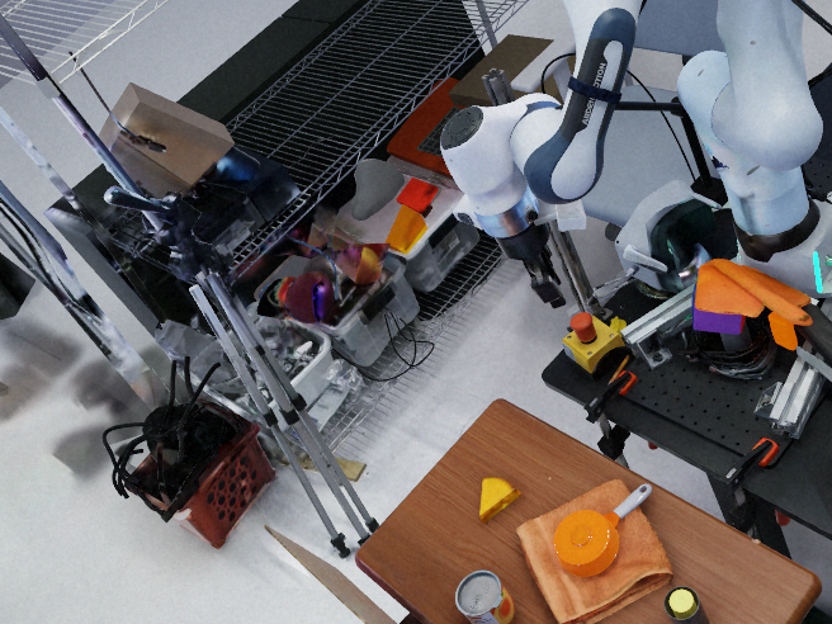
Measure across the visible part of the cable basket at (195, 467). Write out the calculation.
Real size ≈ 37.4 cm
Edges: (152, 412), (251, 507)
Size in the image = √((251 − 152)² + (507 − 412)²) = 137 px
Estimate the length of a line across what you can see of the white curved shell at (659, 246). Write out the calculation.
Real size ≈ 17.9 cm
Edges: (640, 280), (692, 191)
Size in the image = √((692 − 640)² + (280 − 191)²) = 103 px
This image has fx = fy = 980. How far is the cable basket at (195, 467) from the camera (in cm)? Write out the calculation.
Distance = focal length × real size ÷ size in the image = 980 × 37.4 ÷ 137 = 267.5 cm
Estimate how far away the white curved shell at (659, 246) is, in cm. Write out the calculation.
Distance = focal length × real size ÷ size in the image = 980 × 17.9 ÷ 103 = 170.3 cm
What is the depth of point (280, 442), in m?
2.299
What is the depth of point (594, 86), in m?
1.196
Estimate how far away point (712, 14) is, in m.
2.259
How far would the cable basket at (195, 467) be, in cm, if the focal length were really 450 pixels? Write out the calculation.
Distance = focal length × real size ÷ size in the image = 450 × 37.4 ÷ 137 = 122.8 cm
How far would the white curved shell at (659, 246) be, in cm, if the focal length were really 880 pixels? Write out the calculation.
Distance = focal length × real size ÷ size in the image = 880 × 17.9 ÷ 103 = 152.9 cm
